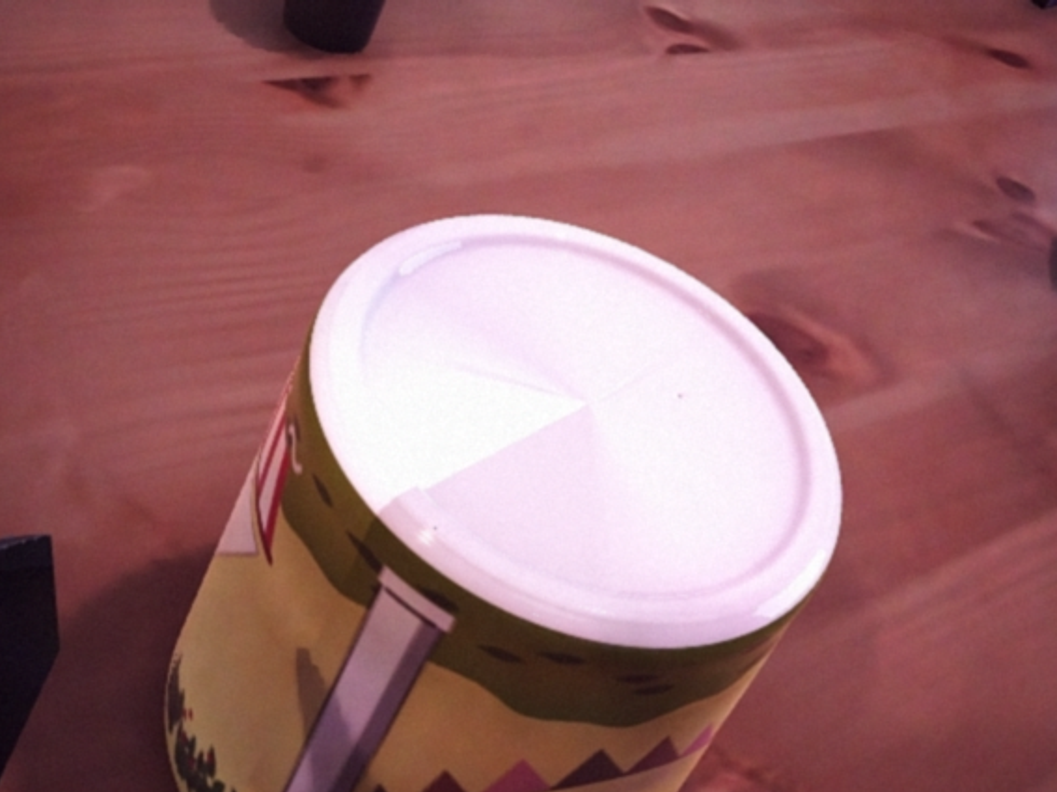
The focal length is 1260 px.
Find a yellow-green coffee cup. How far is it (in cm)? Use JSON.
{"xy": [506, 489], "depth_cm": 14.2}
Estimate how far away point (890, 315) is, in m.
0.340
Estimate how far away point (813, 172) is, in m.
0.380
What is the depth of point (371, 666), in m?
0.143
